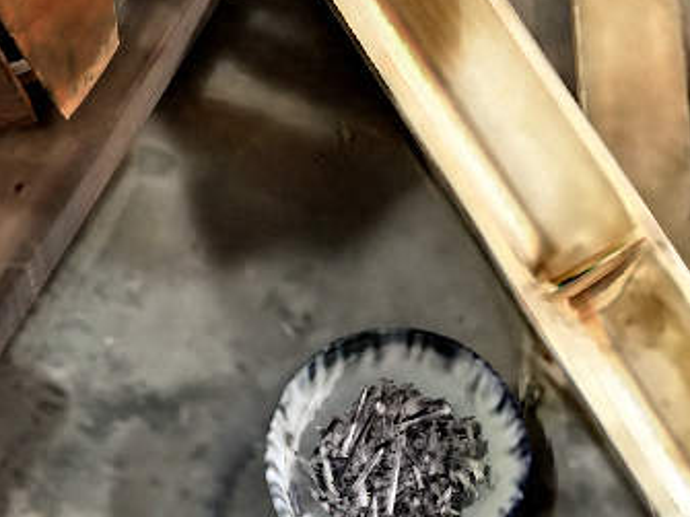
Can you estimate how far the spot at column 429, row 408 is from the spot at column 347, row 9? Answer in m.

My estimate is 0.143 metres.

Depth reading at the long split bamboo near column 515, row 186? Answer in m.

Somewhere near 0.617 metres.

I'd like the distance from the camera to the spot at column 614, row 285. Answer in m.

0.601 metres, roughly.

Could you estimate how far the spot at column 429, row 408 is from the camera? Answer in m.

It's 0.593 metres away.

